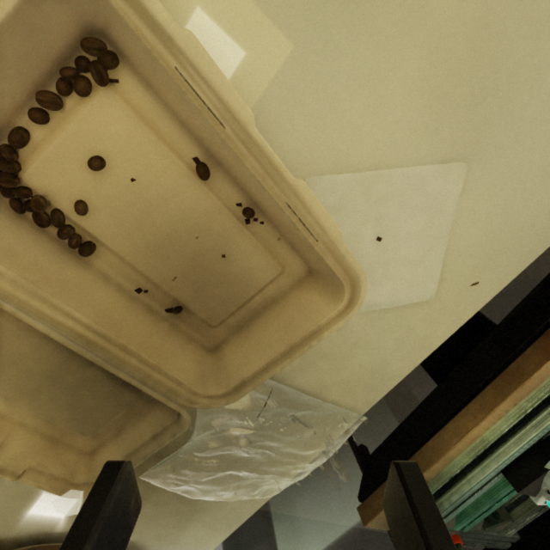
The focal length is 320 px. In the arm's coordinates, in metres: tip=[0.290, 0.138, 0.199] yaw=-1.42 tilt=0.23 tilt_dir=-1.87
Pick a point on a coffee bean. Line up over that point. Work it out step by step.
Coffee bean: at (21, 134)
Spot straight below the gripper: (226, 254)
Gap right in the image ≈ -0.104 m
Gap up in the image ≈ 0.082 m
Image right, in the arm's axes = (cos(yaw), sin(yaw)) = (cos(-1.42), sin(-1.42)) = (0.150, -0.989)
Image up, in the arm's axes = (-sin(yaw), cos(yaw)) = (0.989, 0.150)
Move = gap right · image right + gap up · image up = -0.104 · (0.150, -0.989) + 0.082 · (0.989, 0.150) = (0.065, 0.115) m
New position = tip + move = (0.290, 0.138) + (0.065, 0.115) = (0.355, 0.253) m
Distance to move = √(0.065² + 0.115²) = 0.132 m
Lined up to begin with (within 0.02 m)? 0.132 ≥ 0.02, so no
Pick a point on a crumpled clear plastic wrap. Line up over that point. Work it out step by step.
Crumpled clear plastic wrap: at (230, 460)
Spot straight below the gripper: (226, 254)
Gap right in the image ≈ -0.013 m
Gap up in the image ≈ -0.205 m
Image right, in the arm's axes = (cos(yaw), sin(yaw)) = (cos(-1.42), sin(-1.42)) = (0.150, -0.989)
Image up, in the arm's axes = (-sin(yaw), cos(yaw)) = (0.989, 0.150)
Move = gap right · image right + gap up · image up = -0.013 · (0.150, -0.989) + (-0.205) · (0.989, 0.150) = (-0.205, -0.018) m
New position = tip + move = (0.290, 0.138) + (-0.205, -0.018) = (0.085, 0.120) m
Distance to move = √((-0.205)² + (-0.018)²) = 0.206 m
Lined up to begin with (within 0.02 m)? 0.206 ≥ 0.02, so no
